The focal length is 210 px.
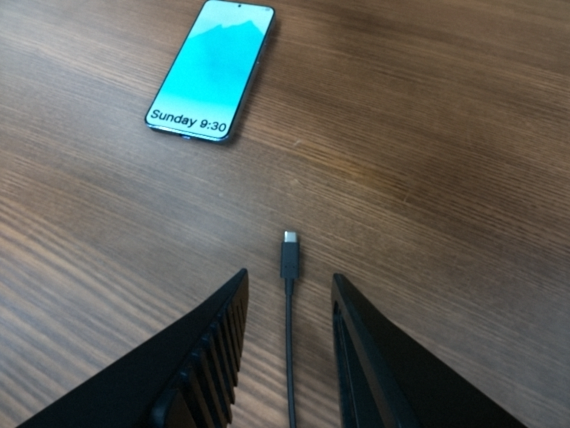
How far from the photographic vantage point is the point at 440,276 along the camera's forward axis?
13.3cm

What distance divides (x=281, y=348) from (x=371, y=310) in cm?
8.5

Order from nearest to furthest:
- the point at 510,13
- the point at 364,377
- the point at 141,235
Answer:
1. the point at 364,377
2. the point at 141,235
3. the point at 510,13

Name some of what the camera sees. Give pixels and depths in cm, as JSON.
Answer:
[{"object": "phone", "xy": [187, 98], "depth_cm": 17.0}, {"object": "black charging cable", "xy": [289, 347], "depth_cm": 12.0}, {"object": "black charging plug", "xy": [286, 261], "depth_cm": 13.2}]

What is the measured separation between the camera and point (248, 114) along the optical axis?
17.3 cm

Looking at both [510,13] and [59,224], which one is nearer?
[59,224]

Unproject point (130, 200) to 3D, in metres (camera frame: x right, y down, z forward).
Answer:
(-0.112, -0.009, 0.154)

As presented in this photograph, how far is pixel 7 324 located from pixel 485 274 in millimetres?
299

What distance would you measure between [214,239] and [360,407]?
114 mm

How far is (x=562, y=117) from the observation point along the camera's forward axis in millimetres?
163

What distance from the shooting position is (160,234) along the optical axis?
146mm

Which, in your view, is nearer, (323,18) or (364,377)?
(364,377)

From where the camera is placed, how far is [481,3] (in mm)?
201

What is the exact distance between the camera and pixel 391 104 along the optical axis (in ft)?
0.562

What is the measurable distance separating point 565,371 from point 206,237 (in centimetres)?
22.0

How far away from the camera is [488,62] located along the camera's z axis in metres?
0.180

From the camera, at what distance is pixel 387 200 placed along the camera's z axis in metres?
0.148

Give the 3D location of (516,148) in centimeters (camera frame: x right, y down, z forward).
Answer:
(17.0, -4.8, 15.6)
